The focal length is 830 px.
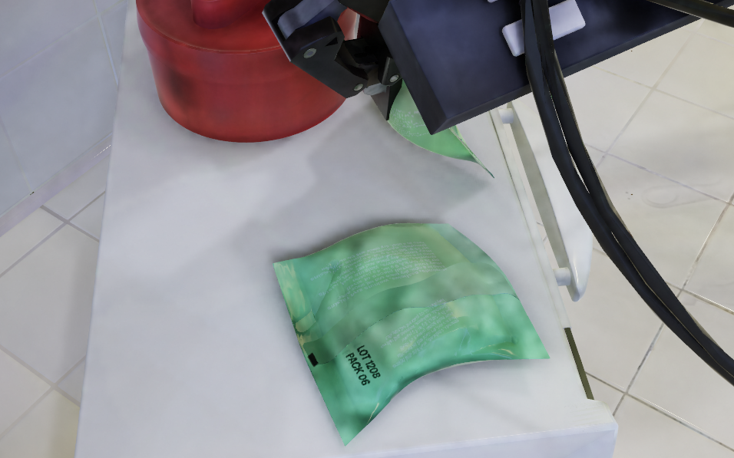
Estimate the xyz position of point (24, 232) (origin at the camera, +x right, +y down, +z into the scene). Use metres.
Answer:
(-0.281, 0.003, 0.679)

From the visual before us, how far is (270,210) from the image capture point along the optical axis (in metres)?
0.421

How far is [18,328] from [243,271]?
303 millimetres

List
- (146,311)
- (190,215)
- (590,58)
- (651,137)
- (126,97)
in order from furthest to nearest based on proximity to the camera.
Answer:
(651,137) > (126,97) > (190,215) > (146,311) > (590,58)

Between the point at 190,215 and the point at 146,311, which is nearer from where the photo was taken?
the point at 146,311

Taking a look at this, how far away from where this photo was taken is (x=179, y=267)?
39.5cm

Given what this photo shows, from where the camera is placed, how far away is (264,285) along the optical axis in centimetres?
38.9

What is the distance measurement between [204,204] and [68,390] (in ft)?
0.782

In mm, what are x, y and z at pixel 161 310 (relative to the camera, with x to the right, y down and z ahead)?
(-94, 37, 378)

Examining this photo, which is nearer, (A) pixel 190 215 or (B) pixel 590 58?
(B) pixel 590 58

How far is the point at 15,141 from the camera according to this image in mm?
658

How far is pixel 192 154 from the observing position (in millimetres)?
448

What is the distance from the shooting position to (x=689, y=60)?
2.745 ft

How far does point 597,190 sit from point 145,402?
0.215m

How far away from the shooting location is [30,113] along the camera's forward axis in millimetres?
658

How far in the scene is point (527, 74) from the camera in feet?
0.718

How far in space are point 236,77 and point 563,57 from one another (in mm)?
227
